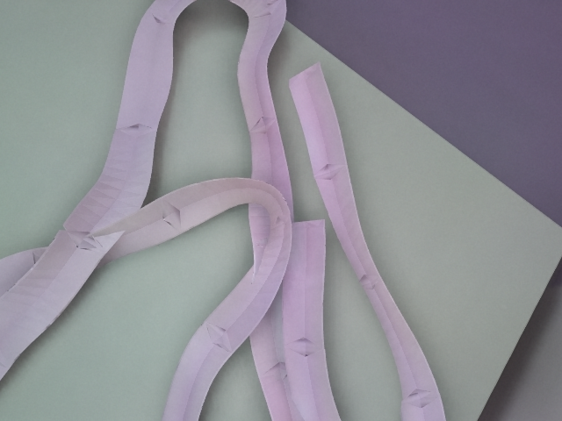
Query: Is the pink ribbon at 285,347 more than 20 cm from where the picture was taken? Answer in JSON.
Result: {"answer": false}
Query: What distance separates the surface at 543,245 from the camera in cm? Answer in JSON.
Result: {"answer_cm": 15.4}
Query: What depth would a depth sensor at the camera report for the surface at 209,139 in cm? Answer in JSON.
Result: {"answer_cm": 14.8}
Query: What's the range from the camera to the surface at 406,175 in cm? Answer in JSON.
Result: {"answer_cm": 15.3}
